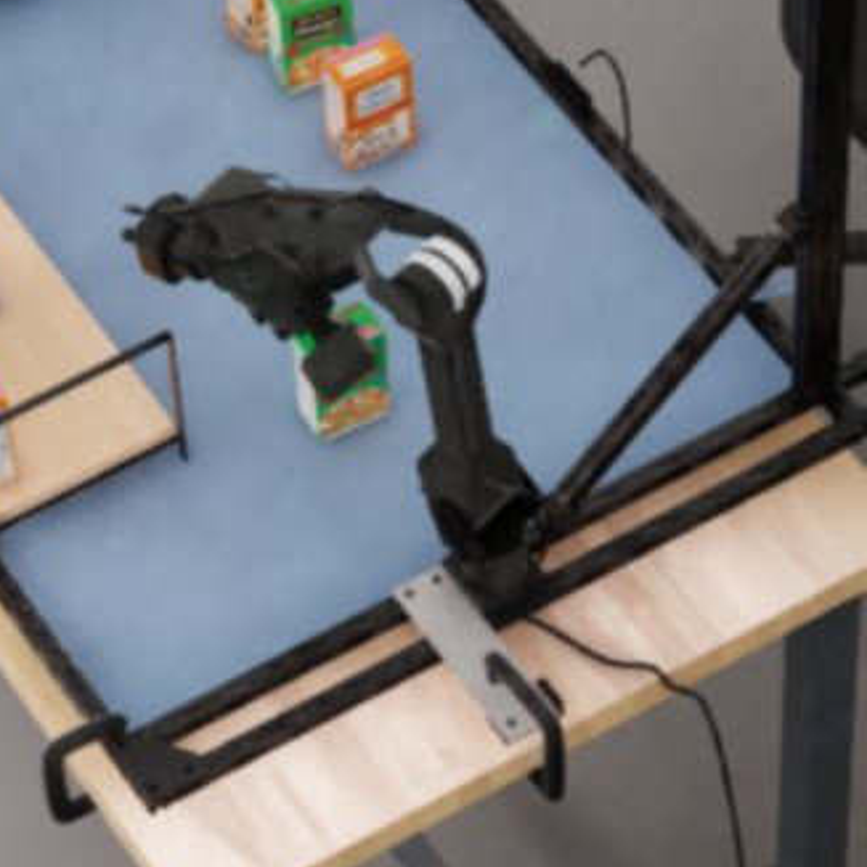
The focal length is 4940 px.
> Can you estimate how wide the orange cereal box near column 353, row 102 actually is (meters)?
Just about 0.08 metres.
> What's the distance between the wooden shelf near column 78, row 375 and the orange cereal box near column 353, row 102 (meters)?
Around 0.47 metres, point to point.
